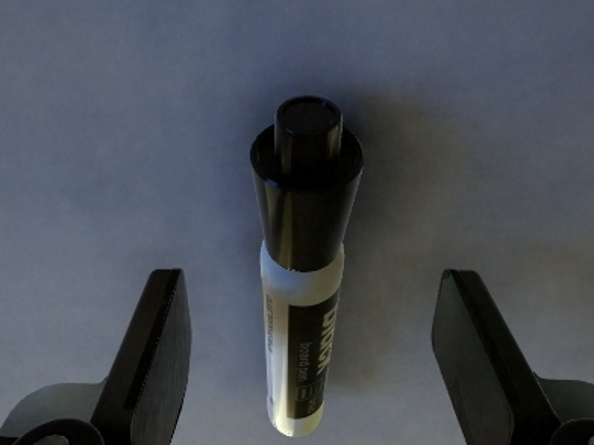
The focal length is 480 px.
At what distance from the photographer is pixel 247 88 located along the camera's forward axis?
0.079 m

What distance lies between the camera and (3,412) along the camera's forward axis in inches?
7.45

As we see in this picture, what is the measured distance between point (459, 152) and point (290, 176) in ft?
0.115

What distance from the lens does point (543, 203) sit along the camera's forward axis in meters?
0.100

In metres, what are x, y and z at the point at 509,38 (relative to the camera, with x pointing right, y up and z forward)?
(0.032, 0.028, 0.073)

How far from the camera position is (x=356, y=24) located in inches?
2.79

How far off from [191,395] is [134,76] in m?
0.134

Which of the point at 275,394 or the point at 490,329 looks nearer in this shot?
the point at 490,329

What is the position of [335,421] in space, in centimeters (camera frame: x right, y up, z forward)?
(1.6, -8.2, 19.8)

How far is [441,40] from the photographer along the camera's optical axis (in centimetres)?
7.3

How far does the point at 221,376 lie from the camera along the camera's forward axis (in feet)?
0.539

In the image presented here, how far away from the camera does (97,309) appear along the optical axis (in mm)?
131

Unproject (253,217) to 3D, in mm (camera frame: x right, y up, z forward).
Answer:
(-9, 1, 103)

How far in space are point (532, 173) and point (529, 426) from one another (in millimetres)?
49

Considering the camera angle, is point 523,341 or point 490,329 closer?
point 490,329

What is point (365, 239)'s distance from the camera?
0.357ft

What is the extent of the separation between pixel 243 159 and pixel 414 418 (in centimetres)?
15.2

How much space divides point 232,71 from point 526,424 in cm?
6.7

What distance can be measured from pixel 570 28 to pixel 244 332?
4.25 inches

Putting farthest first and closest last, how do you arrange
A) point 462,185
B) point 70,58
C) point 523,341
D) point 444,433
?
point 444,433
point 523,341
point 462,185
point 70,58

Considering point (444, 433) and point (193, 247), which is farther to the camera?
point (444, 433)

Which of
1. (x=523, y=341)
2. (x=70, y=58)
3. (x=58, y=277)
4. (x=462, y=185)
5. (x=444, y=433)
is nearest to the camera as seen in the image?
(x=70, y=58)

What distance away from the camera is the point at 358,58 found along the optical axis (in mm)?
75
